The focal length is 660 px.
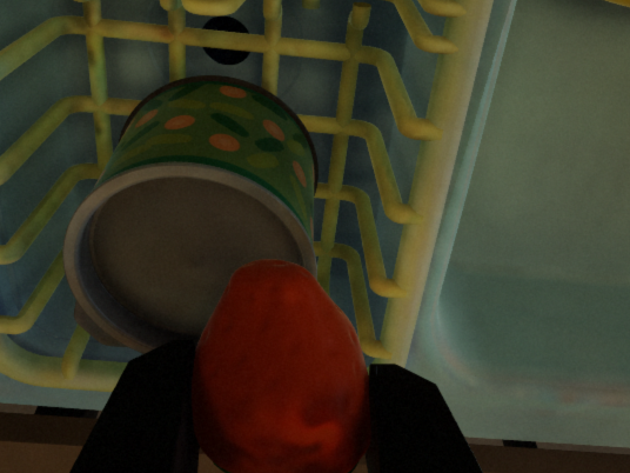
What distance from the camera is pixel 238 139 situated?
0.173 metres

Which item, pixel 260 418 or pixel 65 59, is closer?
pixel 260 418

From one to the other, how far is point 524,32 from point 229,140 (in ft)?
0.340

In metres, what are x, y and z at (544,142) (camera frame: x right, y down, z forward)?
(0.080, -0.033, 0.230)

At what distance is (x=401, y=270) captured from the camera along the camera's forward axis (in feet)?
0.593

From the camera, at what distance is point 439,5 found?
5.52 inches

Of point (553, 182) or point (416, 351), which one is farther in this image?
point (553, 182)

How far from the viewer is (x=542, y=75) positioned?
216 millimetres

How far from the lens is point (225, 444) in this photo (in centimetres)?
12.5

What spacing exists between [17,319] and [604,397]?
18.6cm

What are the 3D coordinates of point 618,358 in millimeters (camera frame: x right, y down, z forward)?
(104, 42, 227)

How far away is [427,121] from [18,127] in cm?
11.6

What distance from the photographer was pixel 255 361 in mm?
122

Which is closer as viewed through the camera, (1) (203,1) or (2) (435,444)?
(2) (435,444)

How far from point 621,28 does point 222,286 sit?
147 mm

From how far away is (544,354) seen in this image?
0.225 metres

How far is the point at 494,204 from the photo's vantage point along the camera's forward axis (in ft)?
0.801
